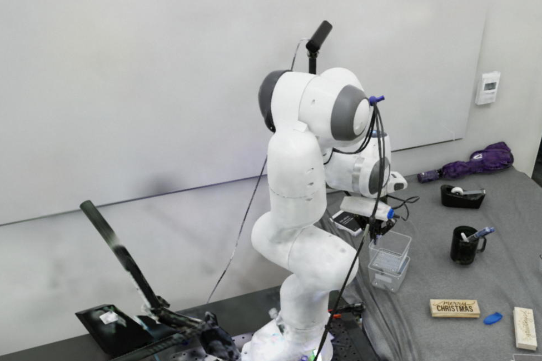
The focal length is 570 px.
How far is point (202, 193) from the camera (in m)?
1.90
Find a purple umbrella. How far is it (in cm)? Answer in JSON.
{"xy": [458, 169], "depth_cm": 219.2}
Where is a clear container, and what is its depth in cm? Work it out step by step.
Position in the image: (386, 249)
Edge pixels: (381, 269), (394, 231)
Size in pixels = sqrt((394 - 381)^2 + (269 - 231)^2) = 40 px
Physical size: about 11.9 cm
Distance from the camera = focal length * physical size / size in pixels = 570 * 11.9 / 40 = 169.6 cm
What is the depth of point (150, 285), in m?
2.02
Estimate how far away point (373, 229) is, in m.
1.65
